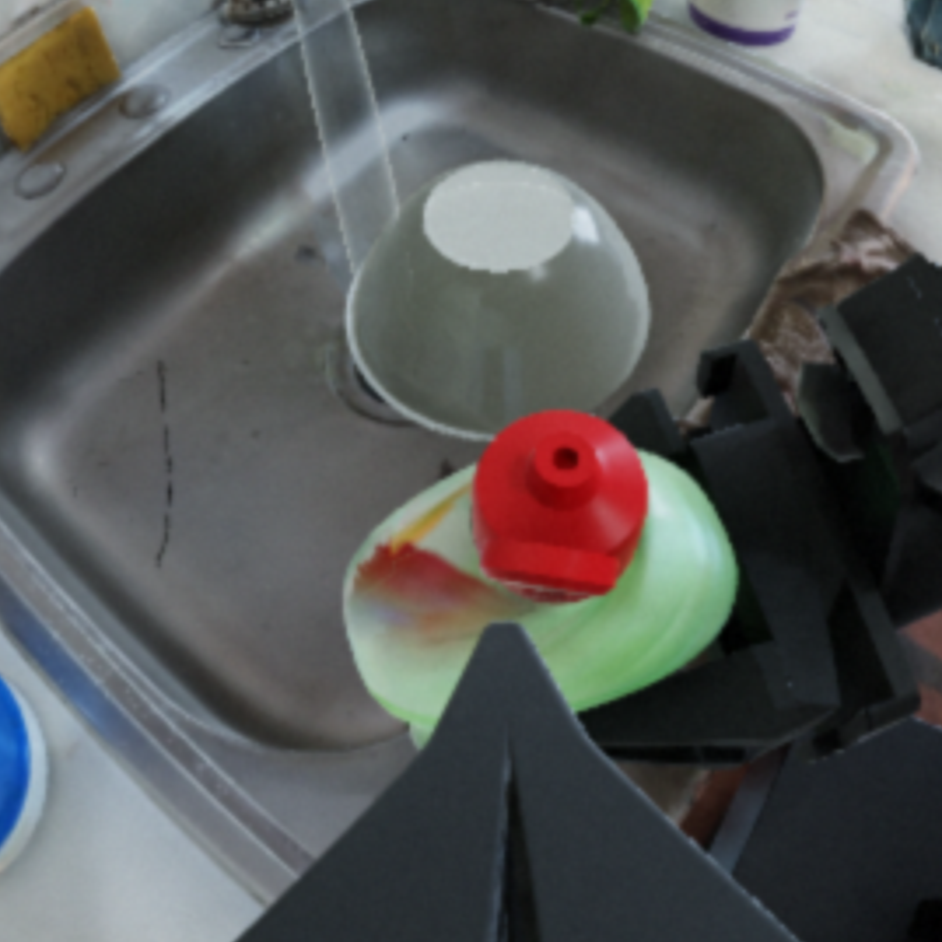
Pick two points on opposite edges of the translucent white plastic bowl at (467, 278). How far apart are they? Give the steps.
True size: about 19.5 cm
Edge pixels: (428, 426), (579, 189)
Size in the image = sqrt((579 - 428)^2 + (426 - 189)^2) = 281 px
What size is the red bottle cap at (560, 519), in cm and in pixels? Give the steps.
True size: about 3.1 cm
Edge pixels: (560, 410), (560, 605)
Size in the image = 605 - 410 = 195 px
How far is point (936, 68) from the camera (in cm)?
58.4
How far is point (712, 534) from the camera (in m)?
0.160
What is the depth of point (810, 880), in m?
0.879
